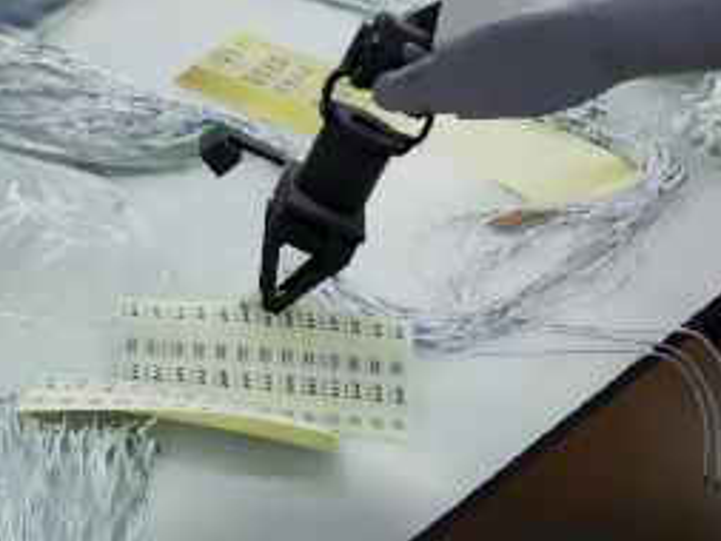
the clear plastic bag at pixel <69, 246> camera depth - 3.77 m
viewer distance to the pale yellow tag sheet at pixel <326, 388> - 3.68 m
pixel <625, 46> distance from viewpoint - 3.56 m
pixel <577, 12> observed depth - 3.55 m
